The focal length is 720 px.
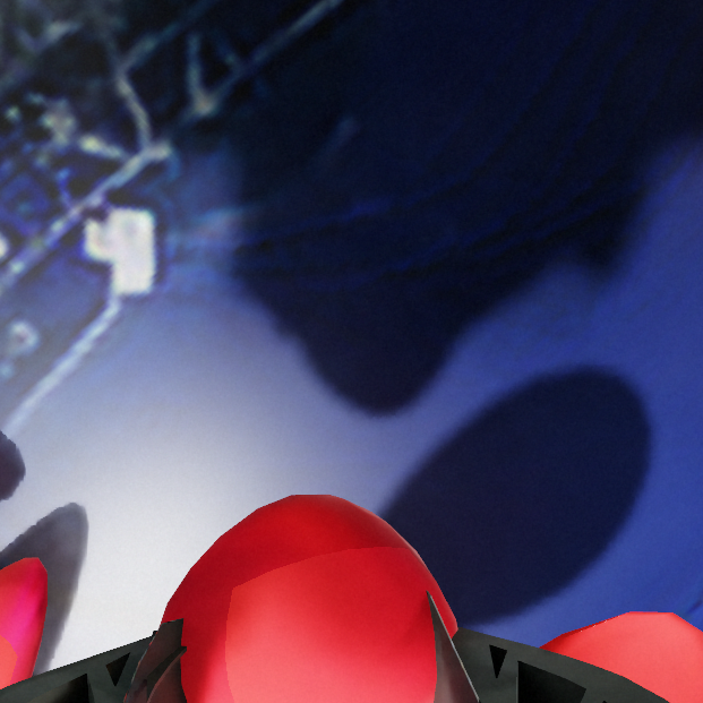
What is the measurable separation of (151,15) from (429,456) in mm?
131

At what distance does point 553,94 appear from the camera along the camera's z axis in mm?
186

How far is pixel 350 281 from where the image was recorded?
0.609 feet

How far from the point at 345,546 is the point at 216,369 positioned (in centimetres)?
9.3

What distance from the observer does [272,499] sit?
19.0cm

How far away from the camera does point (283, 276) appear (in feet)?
0.603

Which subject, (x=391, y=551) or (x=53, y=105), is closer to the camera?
(x=391, y=551)

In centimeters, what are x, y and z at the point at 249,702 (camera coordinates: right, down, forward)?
(-1.3, 4.6, 9.4)

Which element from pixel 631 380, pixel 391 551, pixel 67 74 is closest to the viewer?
pixel 391 551

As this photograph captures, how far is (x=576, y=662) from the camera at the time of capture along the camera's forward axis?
0.089m

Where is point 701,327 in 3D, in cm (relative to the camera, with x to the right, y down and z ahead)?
(9.5, -0.6, 19.7)

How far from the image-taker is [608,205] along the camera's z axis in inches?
7.49

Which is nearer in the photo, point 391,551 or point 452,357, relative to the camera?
point 391,551

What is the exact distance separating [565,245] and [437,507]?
78 millimetres

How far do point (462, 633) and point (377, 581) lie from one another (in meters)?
0.017

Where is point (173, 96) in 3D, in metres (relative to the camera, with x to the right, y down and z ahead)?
(-0.043, -0.062, 0.176)

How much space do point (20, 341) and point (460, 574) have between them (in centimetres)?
13.0

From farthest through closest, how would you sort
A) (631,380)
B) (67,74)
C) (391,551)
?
1. (631,380)
2. (67,74)
3. (391,551)

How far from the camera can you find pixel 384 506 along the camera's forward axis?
0.193 m

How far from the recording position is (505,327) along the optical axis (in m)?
0.191

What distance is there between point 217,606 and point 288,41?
5.39 inches

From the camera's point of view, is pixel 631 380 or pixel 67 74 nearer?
pixel 67 74

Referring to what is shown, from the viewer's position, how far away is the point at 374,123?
7.16 inches
